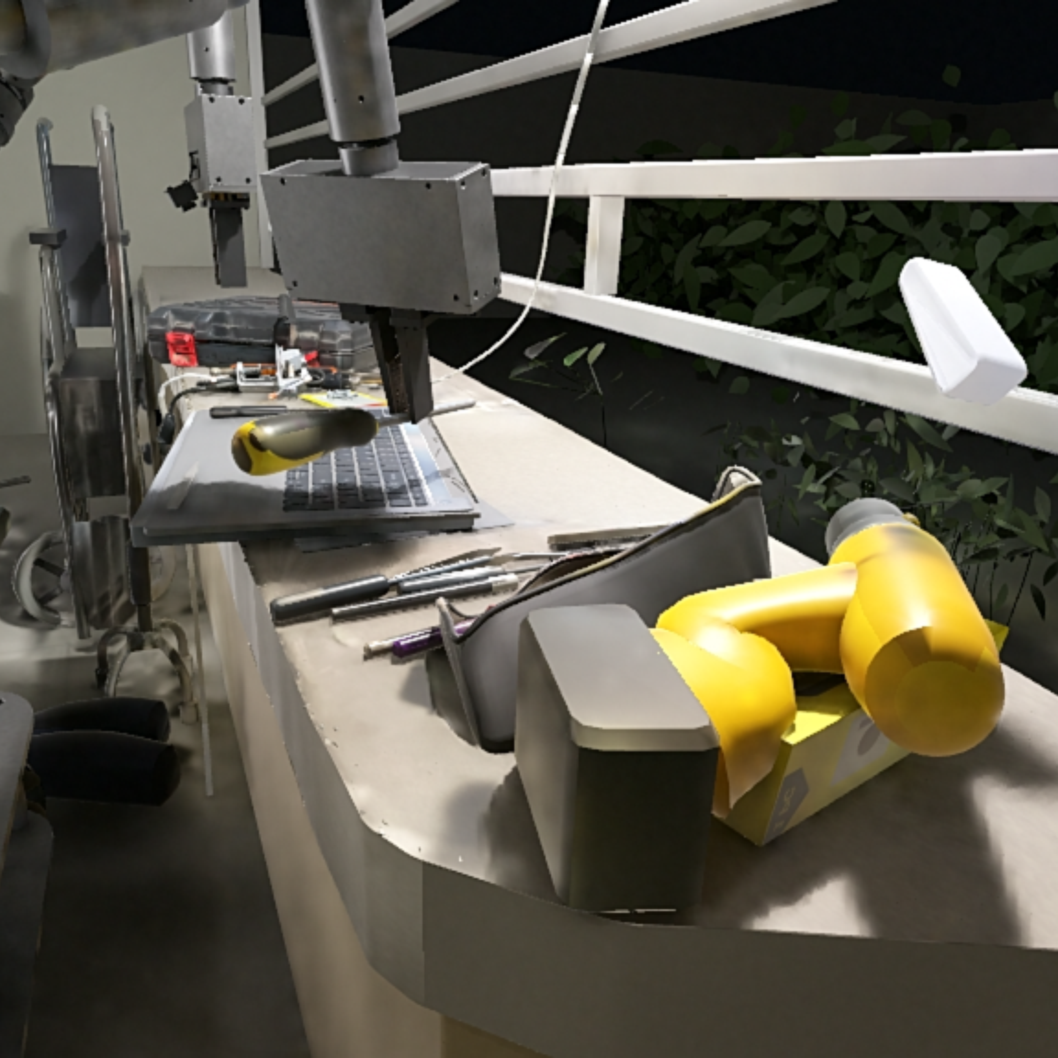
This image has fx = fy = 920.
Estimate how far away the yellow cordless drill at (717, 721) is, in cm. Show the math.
True span ≈ 17.2 cm
Endpoints: (525, 788), (987, 628)
Span in pixels = √((987 − 525)² + (788 − 628)²) = 489 px
Depth = focal length × true span / span in pixels = 920 × 17.2 / 489 = 32.4 cm
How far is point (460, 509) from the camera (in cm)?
66.9
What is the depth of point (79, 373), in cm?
166.1
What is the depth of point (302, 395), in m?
1.092
